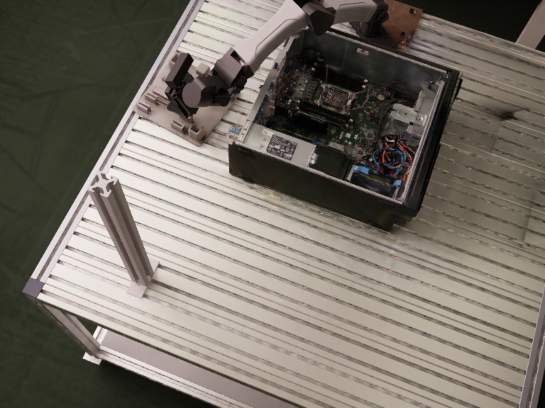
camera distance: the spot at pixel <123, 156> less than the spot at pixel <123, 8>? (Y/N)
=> Y
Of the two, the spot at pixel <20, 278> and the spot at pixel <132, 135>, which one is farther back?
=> The spot at pixel <20, 278>
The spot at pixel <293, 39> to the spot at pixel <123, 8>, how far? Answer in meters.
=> About 1.53 m
